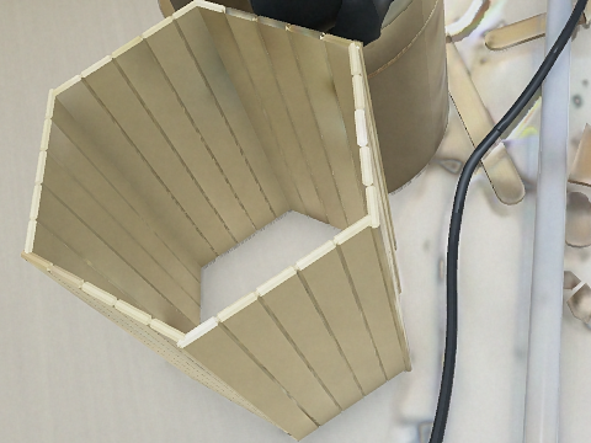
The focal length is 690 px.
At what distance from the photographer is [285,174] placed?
0.239 metres

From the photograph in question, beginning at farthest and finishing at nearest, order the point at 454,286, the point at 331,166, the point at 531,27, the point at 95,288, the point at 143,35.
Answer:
the point at 531,27 > the point at 454,286 > the point at 331,166 > the point at 143,35 > the point at 95,288

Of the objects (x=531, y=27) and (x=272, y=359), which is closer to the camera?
(x=272, y=359)

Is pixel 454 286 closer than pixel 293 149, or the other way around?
pixel 293 149

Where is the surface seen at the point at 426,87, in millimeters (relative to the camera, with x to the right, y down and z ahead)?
(43, -43, 227)

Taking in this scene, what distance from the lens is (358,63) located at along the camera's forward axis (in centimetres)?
15.1

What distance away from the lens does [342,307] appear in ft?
0.518

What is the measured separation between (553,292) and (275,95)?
0.109 metres

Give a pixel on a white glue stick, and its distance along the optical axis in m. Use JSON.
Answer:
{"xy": [557, 89], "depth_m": 0.253}

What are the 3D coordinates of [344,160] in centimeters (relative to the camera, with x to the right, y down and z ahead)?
(1.4, -1.8, 20.6)

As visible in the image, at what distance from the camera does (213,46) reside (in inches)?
7.22

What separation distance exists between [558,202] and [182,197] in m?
0.125

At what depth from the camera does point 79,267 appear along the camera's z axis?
169 mm

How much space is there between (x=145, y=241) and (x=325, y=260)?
0.095 meters

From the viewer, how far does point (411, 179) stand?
26.2cm

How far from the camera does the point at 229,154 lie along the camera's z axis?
0.729ft

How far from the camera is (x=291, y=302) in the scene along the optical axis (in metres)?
0.141

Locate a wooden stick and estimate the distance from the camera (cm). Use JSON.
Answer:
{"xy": [533, 30], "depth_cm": 27.8}

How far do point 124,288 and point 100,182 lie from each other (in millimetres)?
31

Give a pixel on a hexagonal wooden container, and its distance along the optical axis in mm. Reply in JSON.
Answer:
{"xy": [246, 102], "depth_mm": 205}

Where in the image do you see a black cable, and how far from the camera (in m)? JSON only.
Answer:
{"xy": [515, 110], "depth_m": 0.253}
